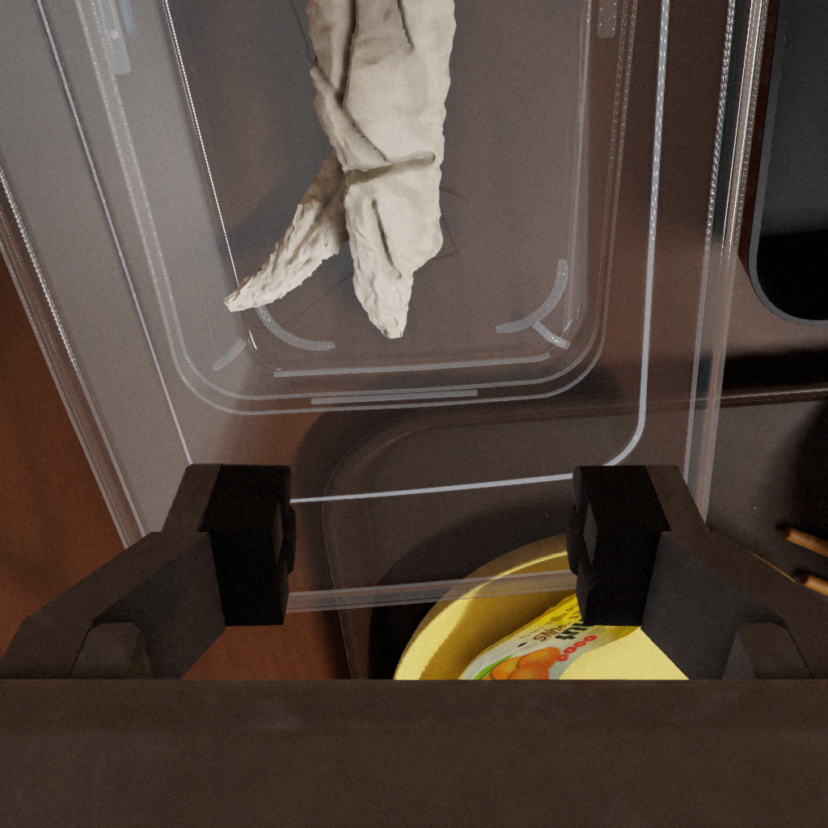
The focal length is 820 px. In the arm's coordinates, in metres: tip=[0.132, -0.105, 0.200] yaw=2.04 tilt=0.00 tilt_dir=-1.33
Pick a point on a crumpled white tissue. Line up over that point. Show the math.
Crumpled white tissue: pixel (375, 104)
Spot straight below the gripper: (425, 225)
Gap right in the picture: about -0.013 m
Gap up in the picture: about 0.035 m
Picture right, in the arm's axes = (cos(yaw), sin(yaw)) = (cos(2.04), sin(2.04)) = (-0.452, 0.892)
Picture up, in the arm's axes = (-sin(yaw), cos(yaw)) = (-0.892, -0.452)
Move = gap right * picture right + gap up * picture up = -0.013 * (-0.452, 0.892) + 0.035 * (-0.892, -0.452) = (-0.025, -0.027) m
Target = tip + move = (0.132, -0.105) + (-0.025, -0.027) = (0.107, -0.132) m
Distance to move = sqrt((-0.025)^2 + (-0.027)^2) = 0.037 m
Lined up before the move (within 0.02 m)? 0.037 >= 0.02, so no
